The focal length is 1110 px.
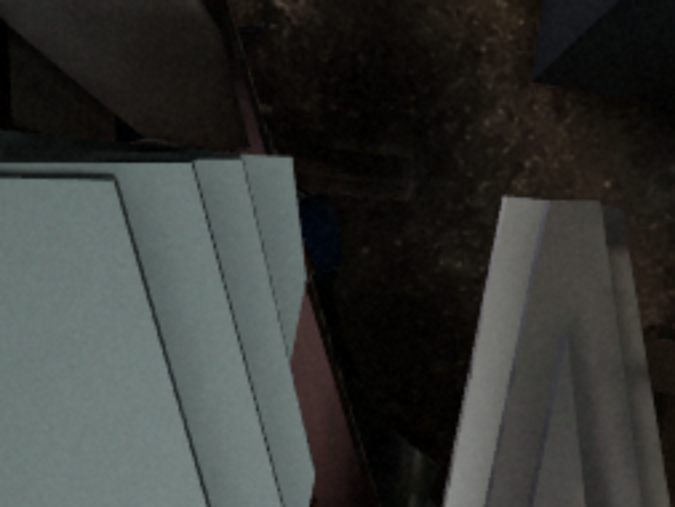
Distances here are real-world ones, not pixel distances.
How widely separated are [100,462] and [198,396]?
19mm

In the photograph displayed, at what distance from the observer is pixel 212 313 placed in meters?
0.181

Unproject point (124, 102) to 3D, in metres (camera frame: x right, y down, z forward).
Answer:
(-0.064, -0.045, 0.334)

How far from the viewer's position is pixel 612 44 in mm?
748

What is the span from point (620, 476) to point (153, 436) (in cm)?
8.2

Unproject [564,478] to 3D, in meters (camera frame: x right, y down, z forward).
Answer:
(0.039, 0.039, 0.192)

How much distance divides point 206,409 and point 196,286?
20 millimetres

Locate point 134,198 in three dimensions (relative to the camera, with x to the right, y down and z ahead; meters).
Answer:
(-0.033, -0.009, 0.180)

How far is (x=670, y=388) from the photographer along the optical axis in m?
0.809

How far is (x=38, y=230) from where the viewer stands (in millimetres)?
176

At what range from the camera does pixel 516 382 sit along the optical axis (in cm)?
19.5

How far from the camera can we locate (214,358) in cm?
18.2

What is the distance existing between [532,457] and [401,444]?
1.835ft

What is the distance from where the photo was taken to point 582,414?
195mm

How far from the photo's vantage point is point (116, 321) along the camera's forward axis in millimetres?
177

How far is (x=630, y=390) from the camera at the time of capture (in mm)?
199
